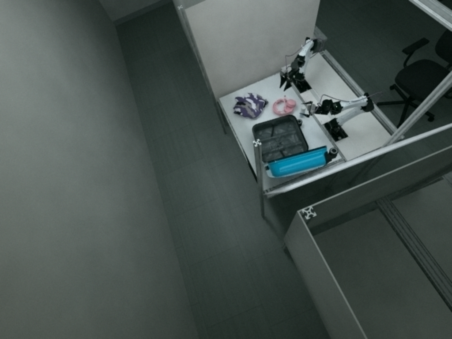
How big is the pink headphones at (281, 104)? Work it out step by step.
Actual size: about 19.3 cm
Opposite edges: (275, 101), (292, 111)
Size in pixels = sqrt((292 - 275)^2 + (111 - 101)^2) = 20 px
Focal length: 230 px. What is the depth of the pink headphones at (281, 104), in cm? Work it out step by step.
Depth = focal length * actual size / size in pixels = 230 * 19.3 / 20 = 221.9 cm
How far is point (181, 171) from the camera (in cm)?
297.8
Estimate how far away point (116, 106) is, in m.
2.717
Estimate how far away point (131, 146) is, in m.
2.616
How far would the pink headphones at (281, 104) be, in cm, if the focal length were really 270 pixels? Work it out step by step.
Depth = focal length * actual size / size in pixels = 270 * 19.3 / 20 = 260.6 cm
